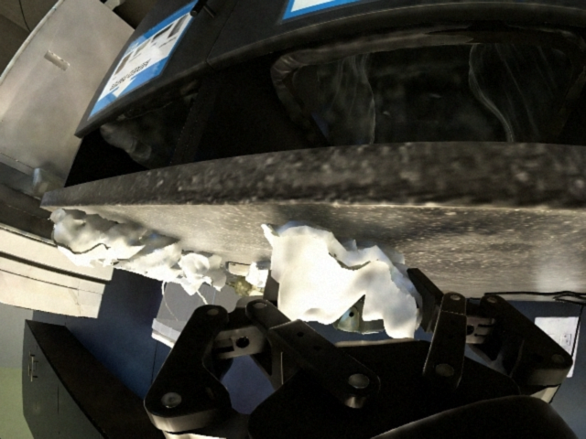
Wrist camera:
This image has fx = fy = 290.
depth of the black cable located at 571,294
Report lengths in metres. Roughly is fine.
The camera is 0.30m from the black cable located at 571,294.
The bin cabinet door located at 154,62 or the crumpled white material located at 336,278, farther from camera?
Probably the bin cabinet door.
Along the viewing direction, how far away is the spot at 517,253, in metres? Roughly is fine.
Close to 0.16m.
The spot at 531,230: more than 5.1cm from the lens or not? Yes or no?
Yes
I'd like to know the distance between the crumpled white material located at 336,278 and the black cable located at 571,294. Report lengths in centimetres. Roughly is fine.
My estimate is 46cm.
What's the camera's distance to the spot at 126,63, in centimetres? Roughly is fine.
Around 47cm.
